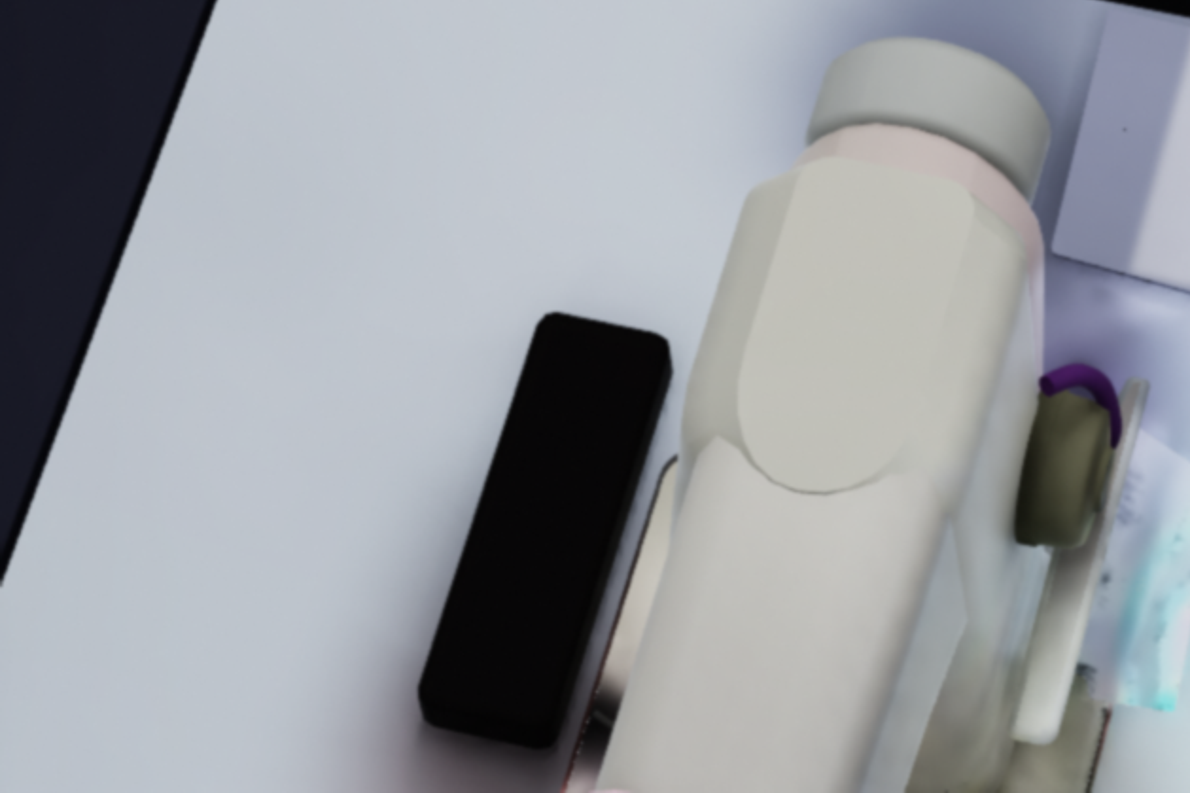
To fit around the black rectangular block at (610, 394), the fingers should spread 0.05m.
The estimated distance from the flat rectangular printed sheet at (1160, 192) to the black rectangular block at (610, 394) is 0.22m.
